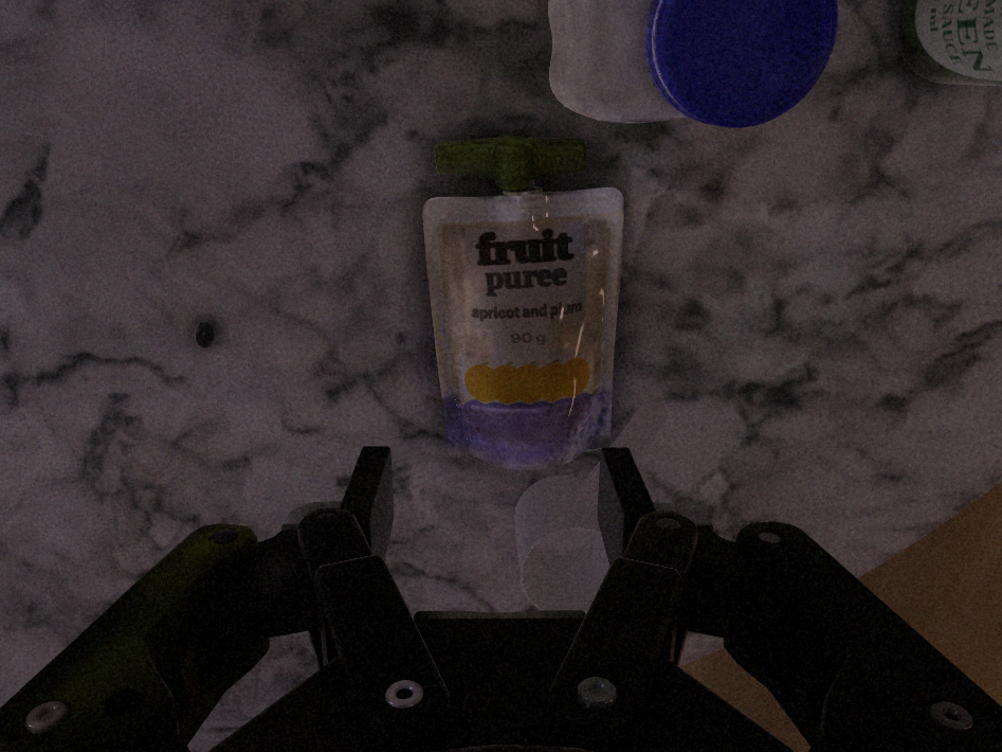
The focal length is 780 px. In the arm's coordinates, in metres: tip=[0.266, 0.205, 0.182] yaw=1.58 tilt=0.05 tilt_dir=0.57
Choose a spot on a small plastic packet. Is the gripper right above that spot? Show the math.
Small plastic packet: pixel (498, 343)
Where the gripper would land: (487, 338)
Gap right in the image ≈ 0.004 m
Gap up in the image ≈ -0.002 m
Image right, in the arm's axes = (cos(yaw), sin(yaw)) = (cos(1.58), sin(1.58)) = (-0.009, 1.000)
Image up, in the arm's axes = (-sin(yaw), cos(yaw)) = (-1.000, -0.009)
Move = gap right × image right + gap up × image up = 0.004 × (-0.009, 1.000) + (-0.002) × (-1.000, -0.009) = (0.002, 0.004) m
Target = tip + move = (0.266, 0.205) + (0.002, 0.004) = (0.268, 0.209) m
Length of the move = √(0.002² + 0.004²) = 0.004 m
Lined up (within 0.02 m)? 0.004 < 0.02, so yes
